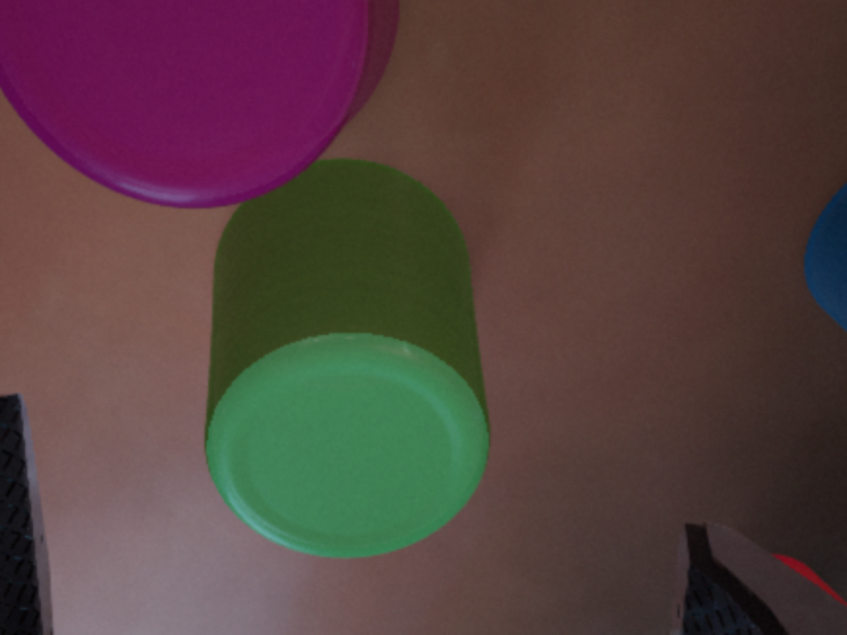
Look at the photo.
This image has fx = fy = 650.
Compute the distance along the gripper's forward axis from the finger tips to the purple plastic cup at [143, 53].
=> 0.006m
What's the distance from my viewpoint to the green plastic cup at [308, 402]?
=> 0.119m
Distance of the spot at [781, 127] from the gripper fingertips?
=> 0.170m
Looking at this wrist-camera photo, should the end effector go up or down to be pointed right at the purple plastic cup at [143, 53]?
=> up
